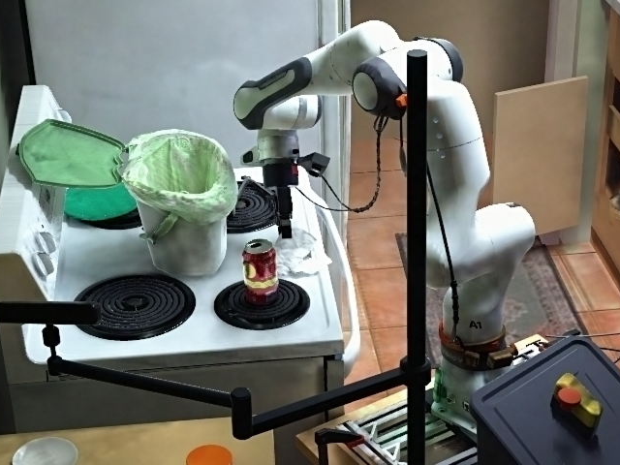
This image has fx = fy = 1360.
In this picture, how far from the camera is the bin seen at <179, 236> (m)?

It's roughly 2.73m from the lens.

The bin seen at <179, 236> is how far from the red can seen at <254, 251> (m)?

About 0.18m apart.

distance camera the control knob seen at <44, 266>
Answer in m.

2.50m from the camera.

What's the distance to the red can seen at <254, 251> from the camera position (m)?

Somewhere near 2.63m.

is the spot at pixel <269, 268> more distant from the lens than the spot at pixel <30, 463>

Yes.

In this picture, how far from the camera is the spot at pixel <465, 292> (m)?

The spot at pixel <465, 292> sits about 2.49m away.

